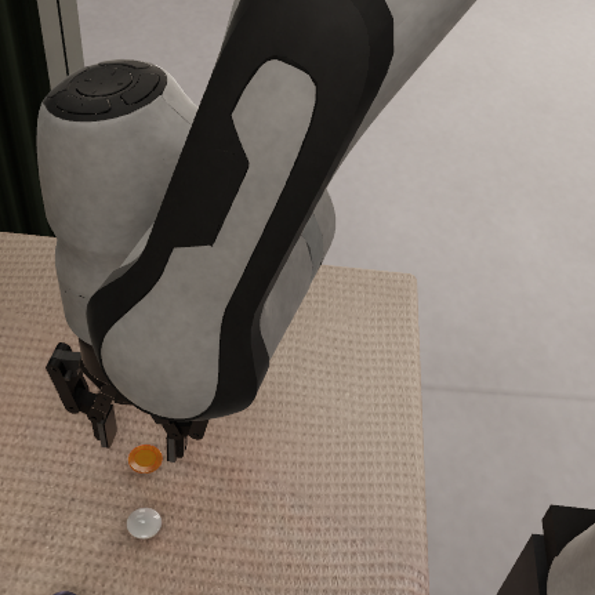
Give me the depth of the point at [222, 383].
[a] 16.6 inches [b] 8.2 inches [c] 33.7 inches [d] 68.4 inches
a
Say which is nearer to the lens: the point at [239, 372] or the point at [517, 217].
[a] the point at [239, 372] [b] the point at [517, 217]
a
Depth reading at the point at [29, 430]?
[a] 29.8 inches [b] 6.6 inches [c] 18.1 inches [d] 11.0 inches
a
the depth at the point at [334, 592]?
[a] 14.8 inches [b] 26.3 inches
b
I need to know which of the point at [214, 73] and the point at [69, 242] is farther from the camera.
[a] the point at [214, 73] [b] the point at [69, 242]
b
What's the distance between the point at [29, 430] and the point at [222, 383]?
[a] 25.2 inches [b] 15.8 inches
b
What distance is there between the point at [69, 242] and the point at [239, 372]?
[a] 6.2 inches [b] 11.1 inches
a
